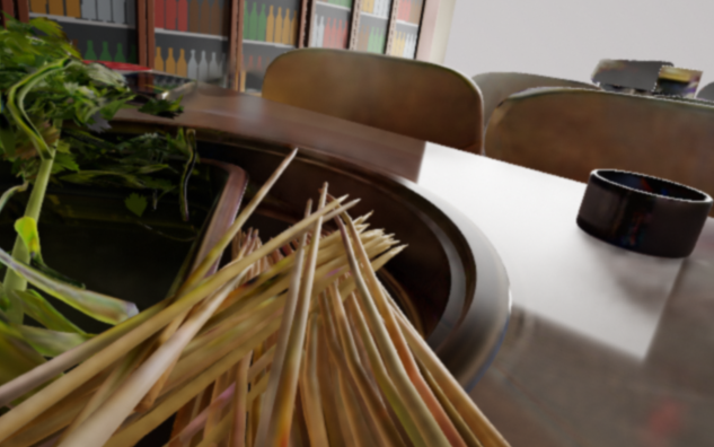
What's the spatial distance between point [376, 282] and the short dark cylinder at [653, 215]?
202 millimetres.
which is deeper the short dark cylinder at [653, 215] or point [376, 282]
The short dark cylinder at [653, 215].
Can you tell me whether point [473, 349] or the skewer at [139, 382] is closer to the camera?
The skewer at [139, 382].
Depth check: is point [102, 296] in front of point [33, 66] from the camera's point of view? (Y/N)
Y.
